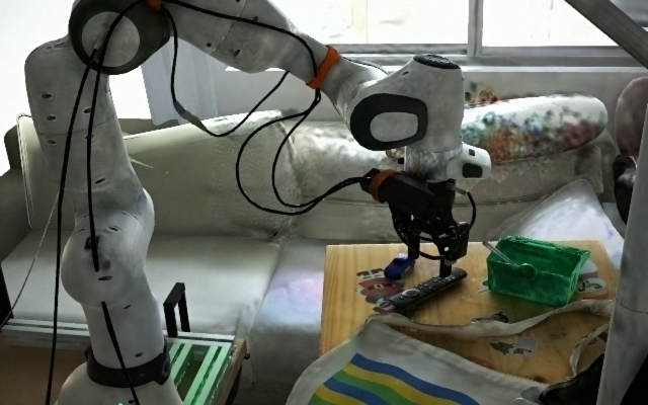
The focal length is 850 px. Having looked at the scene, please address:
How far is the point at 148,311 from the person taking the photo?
1.269 meters

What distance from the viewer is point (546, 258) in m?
1.402

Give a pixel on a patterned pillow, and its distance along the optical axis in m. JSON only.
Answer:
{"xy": [512, 117], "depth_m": 2.662}

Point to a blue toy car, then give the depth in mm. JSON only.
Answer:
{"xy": [394, 270], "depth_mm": 1439}

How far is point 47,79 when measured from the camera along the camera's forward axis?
42.91 inches

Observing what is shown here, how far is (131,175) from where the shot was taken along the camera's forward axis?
121.4 cm

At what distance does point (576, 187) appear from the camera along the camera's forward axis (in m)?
2.579

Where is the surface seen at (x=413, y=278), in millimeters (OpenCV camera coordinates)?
(153, 130, 1443)

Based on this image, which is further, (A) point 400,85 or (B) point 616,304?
(A) point 400,85

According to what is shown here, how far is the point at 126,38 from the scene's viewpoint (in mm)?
1025

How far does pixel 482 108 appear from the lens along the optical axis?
2.734 metres

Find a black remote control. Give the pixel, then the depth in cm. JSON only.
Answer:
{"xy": [438, 286], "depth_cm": 139.1}

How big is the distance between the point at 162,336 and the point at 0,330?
56.3 cm

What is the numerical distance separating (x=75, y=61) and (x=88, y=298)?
317 mm

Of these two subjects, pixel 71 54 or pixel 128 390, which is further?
pixel 128 390

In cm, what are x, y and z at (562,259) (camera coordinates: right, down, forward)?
(39.1, 9.4, 138.8)

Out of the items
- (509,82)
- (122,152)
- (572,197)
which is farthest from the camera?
(509,82)

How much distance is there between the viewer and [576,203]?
2.507 metres

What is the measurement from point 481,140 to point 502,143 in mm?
66

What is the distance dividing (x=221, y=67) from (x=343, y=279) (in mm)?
1809

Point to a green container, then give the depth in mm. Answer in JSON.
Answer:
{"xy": [532, 278], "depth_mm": 1345}
